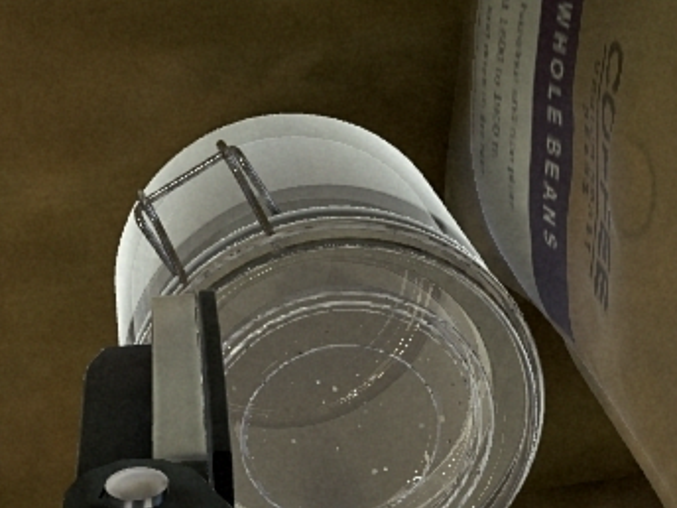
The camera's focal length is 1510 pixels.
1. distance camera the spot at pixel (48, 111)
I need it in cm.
39 cm, roughly.
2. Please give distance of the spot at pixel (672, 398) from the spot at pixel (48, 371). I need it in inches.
8 in or so.
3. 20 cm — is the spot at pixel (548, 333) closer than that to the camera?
No
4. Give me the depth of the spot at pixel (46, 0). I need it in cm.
Maybe 38 cm.
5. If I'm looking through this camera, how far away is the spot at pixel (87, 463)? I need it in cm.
Roughly 13 cm.
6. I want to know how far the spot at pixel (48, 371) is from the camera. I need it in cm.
Depth: 42 cm.
